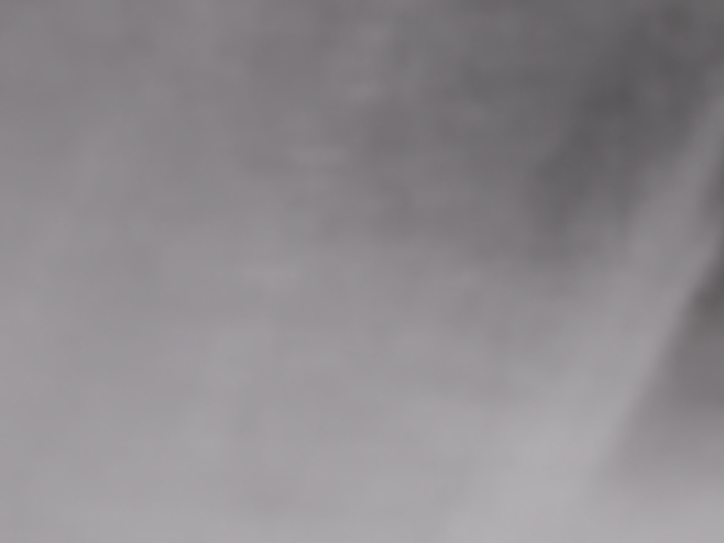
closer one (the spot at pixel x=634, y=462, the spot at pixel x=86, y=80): The spot at pixel x=86, y=80
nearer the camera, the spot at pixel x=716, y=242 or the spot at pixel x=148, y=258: The spot at pixel x=148, y=258
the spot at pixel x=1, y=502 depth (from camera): 5.2 inches
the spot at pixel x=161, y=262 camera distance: 5.1 inches
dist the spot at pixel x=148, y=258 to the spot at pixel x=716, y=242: 2.6 inches
